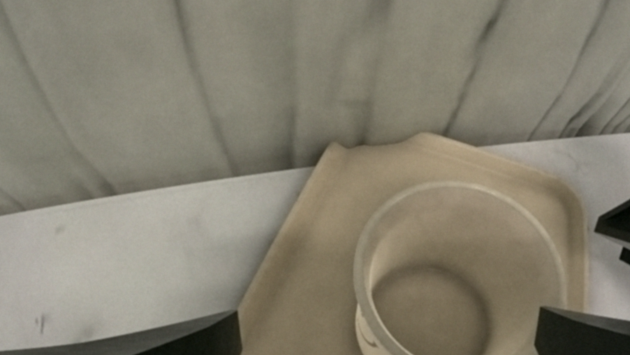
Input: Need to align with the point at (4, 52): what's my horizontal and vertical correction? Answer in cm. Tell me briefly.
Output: Shift 20.1 cm left and 10.4 cm up.
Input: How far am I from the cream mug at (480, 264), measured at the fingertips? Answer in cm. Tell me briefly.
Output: The cream mug at (480, 264) is 10.9 cm away.
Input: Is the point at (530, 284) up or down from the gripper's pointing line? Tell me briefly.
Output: It's down.
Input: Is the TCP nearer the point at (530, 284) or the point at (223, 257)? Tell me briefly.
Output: Looks like the point at (530, 284).
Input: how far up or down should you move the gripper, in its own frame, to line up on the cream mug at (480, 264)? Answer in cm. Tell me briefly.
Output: Move the gripper 1.0 cm down.
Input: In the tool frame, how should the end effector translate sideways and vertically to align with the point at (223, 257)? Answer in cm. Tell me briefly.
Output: Shift 8.8 cm left and 1.4 cm down.
